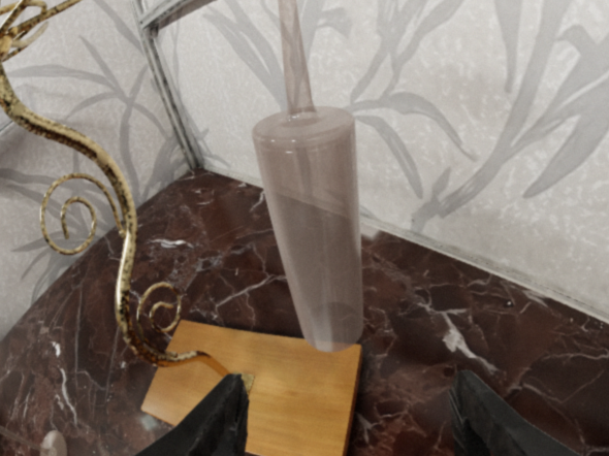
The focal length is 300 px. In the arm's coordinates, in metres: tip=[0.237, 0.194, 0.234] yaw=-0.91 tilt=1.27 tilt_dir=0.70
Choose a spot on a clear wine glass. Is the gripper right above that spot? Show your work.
Clear wine glass: at (327, 252)
Where the gripper would land: (371, 449)
Offset right in the image ≈ -0.007 m
Offset up in the image ≈ 0.058 m
Image right, in the arm's axes = (cos(yaw), sin(yaw)) = (cos(-0.91), sin(-0.91)) = (0.614, -0.790)
Image up, in the arm's axes = (-sin(yaw), cos(yaw)) = (0.790, 0.614)
Move = offset right × image right + offset up × image up = -0.007 × (0.614, -0.790) + 0.058 × (0.790, 0.614) = (0.042, 0.041) m
New position = tip + move = (0.237, 0.194) + (0.042, 0.041) = (0.279, 0.235) m
Distance to move = √(0.042² + 0.041²) = 0.059 m
Lined up (within 0.02 m)? 0.059 ≥ 0.02, so no
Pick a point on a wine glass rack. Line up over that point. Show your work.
Wine glass rack: at (285, 424)
Where the gripper would land: (371, 449)
Offset right in the image ≈ -0.069 m
Offset up in the image ≈ 0.020 m
Image right, in the arm's axes = (cos(yaw), sin(yaw)) = (cos(-0.91), sin(-0.91)) = (0.614, -0.790)
Image up, in the arm's axes = (-sin(yaw), cos(yaw)) = (0.790, 0.614)
Move = offset right × image right + offset up × image up = -0.069 × (0.614, -0.790) + 0.020 × (0.790, 0.614) = (-0.027, 0.067) m
New position = tip + move = (0.237, 0.194) + (-0.027, 0.067) = (0.210, 0.261) m
Distance to move = √((-0.027)² + 0.067²) = 0.072 m
Lined up before the move (within 0.02 m)? 0.072 ≥ 0.02, so no
